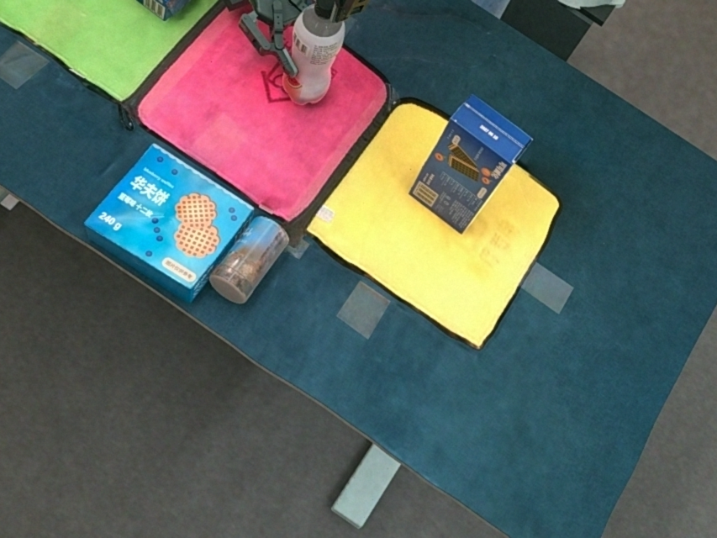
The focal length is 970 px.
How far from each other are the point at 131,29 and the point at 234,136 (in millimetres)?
227

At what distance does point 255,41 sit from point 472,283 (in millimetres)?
459

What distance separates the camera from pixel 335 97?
1.451m

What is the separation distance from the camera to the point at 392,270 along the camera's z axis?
1.363 metres

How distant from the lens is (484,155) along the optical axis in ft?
4.048

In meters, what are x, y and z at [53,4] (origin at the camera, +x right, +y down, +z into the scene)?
(-0.445, -0.386, 1.414)

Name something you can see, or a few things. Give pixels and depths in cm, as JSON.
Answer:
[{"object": "clear container", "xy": [266, 246], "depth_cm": 128.1}, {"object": "yellow mat", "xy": [381, 174], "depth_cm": 141.7}, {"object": "light blue cookie box", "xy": [178, 247], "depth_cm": 126.0}]

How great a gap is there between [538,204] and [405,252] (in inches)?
8.99

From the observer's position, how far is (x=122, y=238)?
1249mm

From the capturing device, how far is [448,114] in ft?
4.858

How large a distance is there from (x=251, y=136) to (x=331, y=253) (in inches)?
8.28

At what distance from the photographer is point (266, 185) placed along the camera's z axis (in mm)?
1373

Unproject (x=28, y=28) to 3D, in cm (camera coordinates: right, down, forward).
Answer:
(-47.4, -34.6, 139.1)

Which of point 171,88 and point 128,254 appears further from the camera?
point 171,88

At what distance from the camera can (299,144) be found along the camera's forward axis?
1.409 metres

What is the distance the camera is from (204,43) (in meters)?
1.441

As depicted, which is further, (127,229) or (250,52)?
(250,52)

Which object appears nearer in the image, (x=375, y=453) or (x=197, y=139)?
(x=197, y=139)
